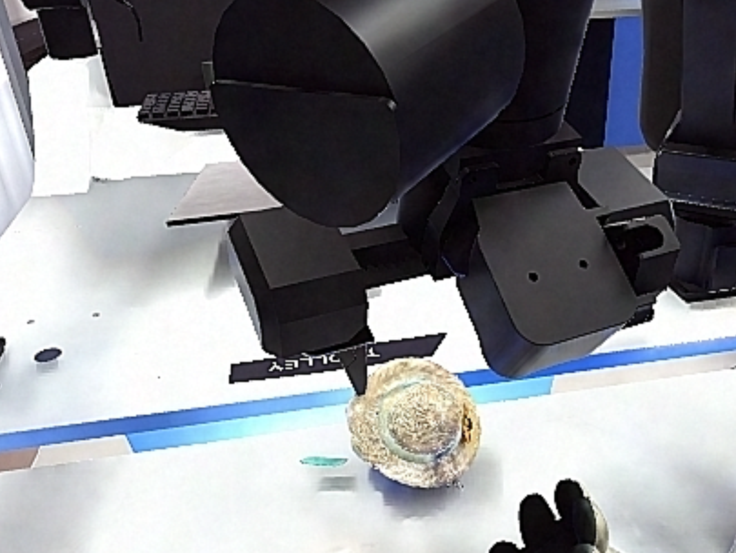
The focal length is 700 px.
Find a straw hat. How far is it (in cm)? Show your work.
Position in the image: (409, 430)
Edges: (392, 478), (437, 364)
Size in the image = √((437 − 392)² + (478 − 364)²) = 123 px
Real size ≈ 7.2 cm
Depth = focal length × real size ÷ size in the image = 700 × 7.2 ÷ 123 = 41.0 cm
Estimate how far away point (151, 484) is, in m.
0.419
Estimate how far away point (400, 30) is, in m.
0.151
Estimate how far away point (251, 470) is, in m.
0.428
